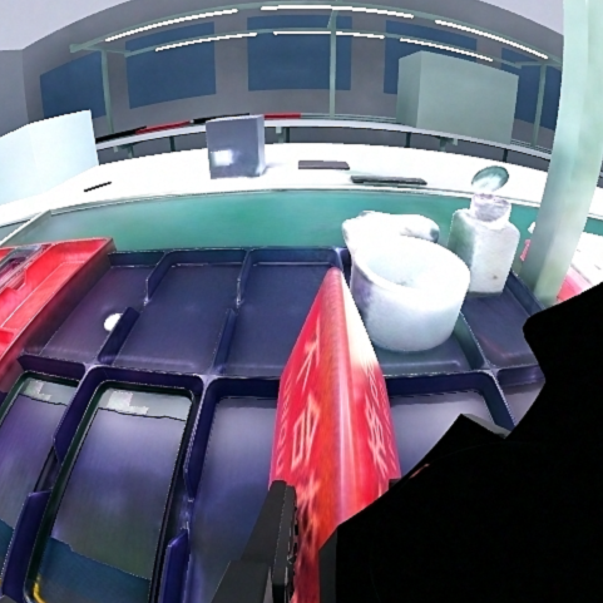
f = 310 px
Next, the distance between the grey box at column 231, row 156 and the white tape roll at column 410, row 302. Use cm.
Roughly 55.1 cm in a straight line.
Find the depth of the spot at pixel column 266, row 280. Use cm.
30.9 cm.
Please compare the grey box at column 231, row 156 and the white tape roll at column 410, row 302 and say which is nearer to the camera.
The white tape roll is closest.
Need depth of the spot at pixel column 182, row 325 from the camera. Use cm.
Close to 25.4 cm.
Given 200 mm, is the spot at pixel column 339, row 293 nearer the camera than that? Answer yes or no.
yes
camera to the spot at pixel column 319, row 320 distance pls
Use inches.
It's about 4.6 in away.
